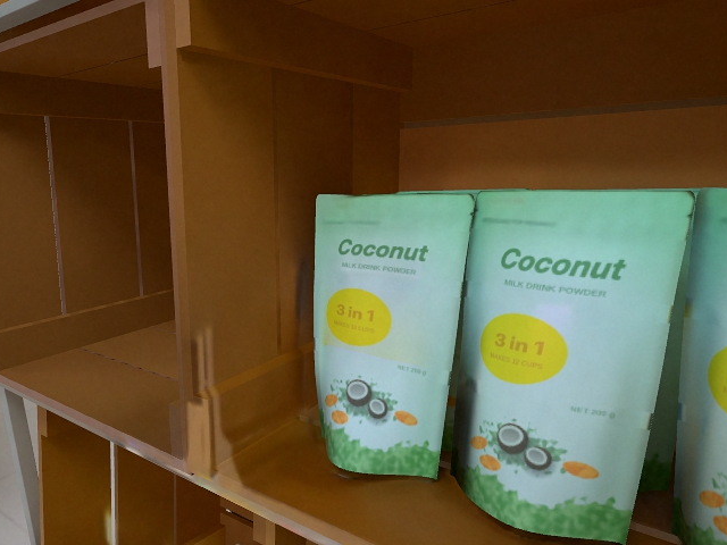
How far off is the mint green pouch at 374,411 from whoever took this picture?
About 426 mm from the camera.
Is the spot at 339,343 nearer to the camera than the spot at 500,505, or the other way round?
Looks like the spot at 500,505.
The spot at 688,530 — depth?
Its depth is about 344 mm.
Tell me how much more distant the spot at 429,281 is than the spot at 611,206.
By about 58 mm.
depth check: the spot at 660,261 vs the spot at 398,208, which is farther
My answer is the spot at 398,208.
